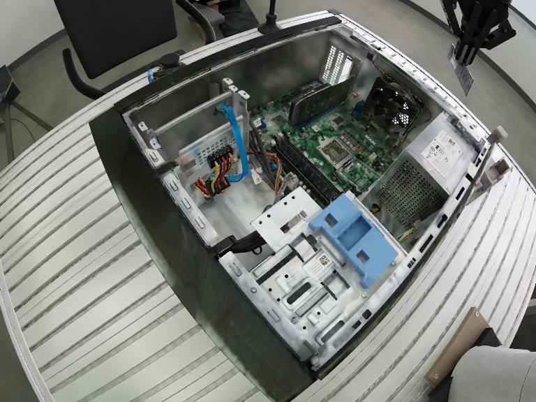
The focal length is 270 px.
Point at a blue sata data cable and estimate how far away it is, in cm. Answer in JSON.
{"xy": [225, 110], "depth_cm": 24.1}
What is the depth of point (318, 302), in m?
0.211
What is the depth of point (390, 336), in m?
0.360
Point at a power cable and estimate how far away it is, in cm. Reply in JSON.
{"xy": [220, 181], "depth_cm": 26.1}
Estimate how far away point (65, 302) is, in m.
0.328
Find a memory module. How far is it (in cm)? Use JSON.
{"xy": [325, 187], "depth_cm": 39.8}
